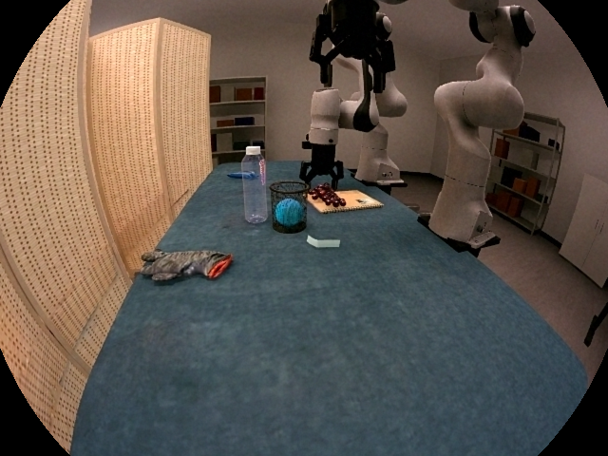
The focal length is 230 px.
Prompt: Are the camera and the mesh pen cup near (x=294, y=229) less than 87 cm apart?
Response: yes

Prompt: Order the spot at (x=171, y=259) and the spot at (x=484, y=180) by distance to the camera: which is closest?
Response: the spot at (x=171, y=259)

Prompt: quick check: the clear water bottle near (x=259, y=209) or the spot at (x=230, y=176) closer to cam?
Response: the clear water bottle near (x=259, y=209)

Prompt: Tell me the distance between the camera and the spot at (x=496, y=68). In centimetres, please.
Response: around 28.3 cm

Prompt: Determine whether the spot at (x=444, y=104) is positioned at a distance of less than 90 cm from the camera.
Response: yes

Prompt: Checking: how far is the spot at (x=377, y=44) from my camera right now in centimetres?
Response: around 27.4 cm

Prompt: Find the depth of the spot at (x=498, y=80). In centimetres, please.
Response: around 26.8 cm

